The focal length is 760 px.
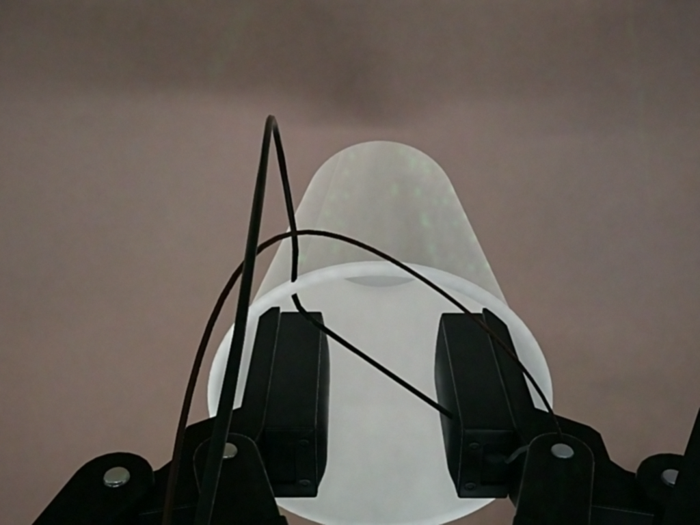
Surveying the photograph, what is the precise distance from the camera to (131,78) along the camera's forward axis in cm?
33.5

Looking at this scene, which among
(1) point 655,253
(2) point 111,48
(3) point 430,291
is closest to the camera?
(3) point 430,291

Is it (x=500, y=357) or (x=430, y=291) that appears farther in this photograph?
(x=430, y=291)

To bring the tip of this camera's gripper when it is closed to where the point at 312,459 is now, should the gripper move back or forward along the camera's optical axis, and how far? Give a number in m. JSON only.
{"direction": "back", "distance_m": 0.042}

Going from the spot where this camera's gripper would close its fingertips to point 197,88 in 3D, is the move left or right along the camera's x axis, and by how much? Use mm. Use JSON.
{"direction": "left", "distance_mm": 75}

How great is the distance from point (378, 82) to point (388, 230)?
17.1 centimetres

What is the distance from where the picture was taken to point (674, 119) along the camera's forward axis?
340mm

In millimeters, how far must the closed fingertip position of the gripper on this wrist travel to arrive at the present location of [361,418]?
35

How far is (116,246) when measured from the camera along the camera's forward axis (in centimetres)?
37.1

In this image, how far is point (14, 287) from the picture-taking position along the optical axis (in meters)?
0.381

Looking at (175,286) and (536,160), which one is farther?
(175,286)

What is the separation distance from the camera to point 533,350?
6.45 inches

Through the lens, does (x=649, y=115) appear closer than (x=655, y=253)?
Yes

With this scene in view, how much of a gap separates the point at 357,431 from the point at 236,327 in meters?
0.148

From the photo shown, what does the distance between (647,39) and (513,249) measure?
110 millimetres

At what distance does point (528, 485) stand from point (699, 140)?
0.264 m

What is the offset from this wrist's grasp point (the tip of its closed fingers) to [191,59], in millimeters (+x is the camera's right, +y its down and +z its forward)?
(-77, -108, 133)

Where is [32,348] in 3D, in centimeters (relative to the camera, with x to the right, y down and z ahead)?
(-16.5, 4.5, 39.7)

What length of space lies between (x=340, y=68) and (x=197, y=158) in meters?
0.078

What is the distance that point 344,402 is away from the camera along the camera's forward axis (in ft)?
0.740

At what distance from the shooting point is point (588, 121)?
341mm

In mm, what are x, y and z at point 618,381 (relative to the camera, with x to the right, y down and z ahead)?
(141, 62, 402)

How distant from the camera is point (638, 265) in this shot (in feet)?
1.221

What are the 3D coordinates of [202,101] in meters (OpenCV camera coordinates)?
(-0.065, -0.072, 0.339)

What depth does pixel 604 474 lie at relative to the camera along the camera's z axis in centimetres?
14.0

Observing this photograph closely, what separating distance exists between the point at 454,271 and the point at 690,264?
249mm

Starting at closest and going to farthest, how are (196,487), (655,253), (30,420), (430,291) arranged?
(196,487) → (430,291) → (655,253) → (30,420)
